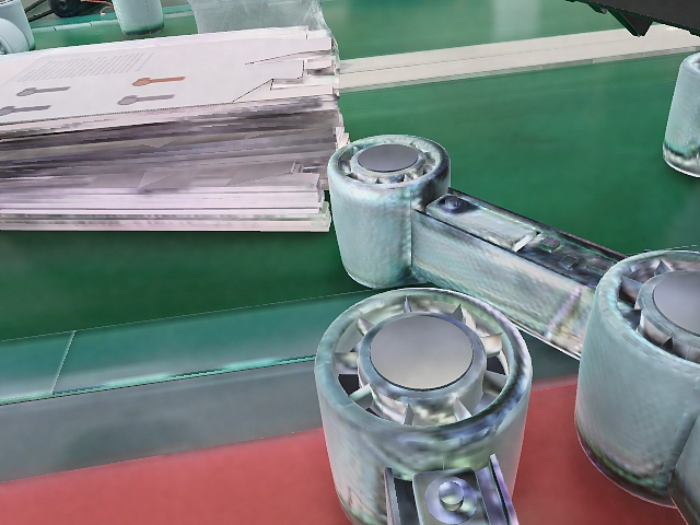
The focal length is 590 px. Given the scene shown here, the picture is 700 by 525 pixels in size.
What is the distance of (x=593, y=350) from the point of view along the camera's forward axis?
0.180m

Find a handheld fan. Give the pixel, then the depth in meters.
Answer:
(419,365), 0.160 meters

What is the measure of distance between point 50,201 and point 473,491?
12.35 inches

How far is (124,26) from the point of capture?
29.90 inches

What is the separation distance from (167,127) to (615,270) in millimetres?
267

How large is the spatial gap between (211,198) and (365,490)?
22.2 centimetres

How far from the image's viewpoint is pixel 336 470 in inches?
6.89

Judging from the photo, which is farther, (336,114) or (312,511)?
(336,114)

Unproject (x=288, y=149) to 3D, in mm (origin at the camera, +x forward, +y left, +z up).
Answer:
(359, 38, 69)

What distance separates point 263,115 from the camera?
34.8cm

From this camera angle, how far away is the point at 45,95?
13.65 inches

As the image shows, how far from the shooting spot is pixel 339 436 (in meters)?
0.158

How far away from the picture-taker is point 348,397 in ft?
0.510

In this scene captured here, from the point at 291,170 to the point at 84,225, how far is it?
0.135m

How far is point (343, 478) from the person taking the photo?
0.171m

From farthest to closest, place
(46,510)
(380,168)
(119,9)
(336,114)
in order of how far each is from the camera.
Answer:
(119,9) > (336,114) > (380,168) > (46,510)

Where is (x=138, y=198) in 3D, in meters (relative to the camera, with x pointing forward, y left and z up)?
(0.348, 0.125, 0.038)

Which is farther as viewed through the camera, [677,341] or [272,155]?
[272,155]
